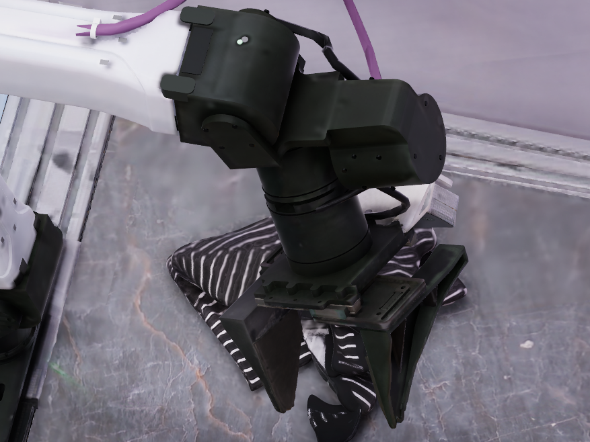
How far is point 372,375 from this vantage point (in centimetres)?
141.7

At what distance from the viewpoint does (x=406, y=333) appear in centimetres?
143.8

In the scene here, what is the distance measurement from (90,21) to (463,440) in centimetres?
56.7

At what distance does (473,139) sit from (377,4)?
0.18 meters

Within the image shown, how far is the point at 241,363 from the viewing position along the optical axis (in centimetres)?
176.6

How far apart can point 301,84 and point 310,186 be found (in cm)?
6.6

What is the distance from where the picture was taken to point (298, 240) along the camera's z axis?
55.87 inches

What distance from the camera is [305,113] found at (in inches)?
53.82

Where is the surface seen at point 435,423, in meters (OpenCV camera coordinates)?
(0.113, 0.163, 1.769)

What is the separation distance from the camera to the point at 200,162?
186.5 cm

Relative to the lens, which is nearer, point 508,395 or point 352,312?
point 352,312

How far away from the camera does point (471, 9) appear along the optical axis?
181.6 cm

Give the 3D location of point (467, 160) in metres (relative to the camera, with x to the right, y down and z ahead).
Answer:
(0.148, -0.052, 1.898)

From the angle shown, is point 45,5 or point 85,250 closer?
point 45,5

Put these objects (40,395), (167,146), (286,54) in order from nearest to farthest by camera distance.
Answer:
1. (286,54)
2. (40,395)
3. (167,146)

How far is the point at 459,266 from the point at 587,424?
0.38 meters

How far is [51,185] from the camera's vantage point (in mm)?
1840

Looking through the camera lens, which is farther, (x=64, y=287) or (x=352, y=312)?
(x=64, y=287)

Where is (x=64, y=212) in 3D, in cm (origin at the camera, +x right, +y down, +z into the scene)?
(-19.2, -0.7, 183.9)

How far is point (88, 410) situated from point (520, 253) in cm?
38.5

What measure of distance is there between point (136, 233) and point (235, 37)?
19.99 inches

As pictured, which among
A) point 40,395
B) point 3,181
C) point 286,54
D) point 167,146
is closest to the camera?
point 286,54

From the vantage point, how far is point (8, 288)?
1616 mm
